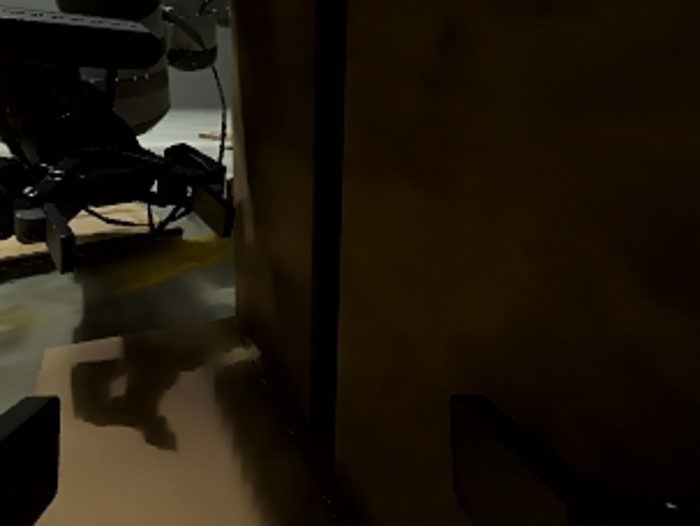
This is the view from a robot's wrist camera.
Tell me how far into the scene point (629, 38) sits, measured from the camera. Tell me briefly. Maybe 7.9 cm.
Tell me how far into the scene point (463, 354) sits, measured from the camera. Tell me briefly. Maybe 13.2 cm.
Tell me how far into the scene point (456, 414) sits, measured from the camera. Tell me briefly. Maybe 10.5 cm.
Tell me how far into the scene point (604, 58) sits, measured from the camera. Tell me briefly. Maybe 8.3 cm.
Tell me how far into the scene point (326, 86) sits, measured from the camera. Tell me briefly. Maybe 32.0 cm.
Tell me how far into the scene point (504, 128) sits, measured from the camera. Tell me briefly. Maybe 10.4 cm.
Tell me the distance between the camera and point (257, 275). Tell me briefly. Depth: 29.0 cm.
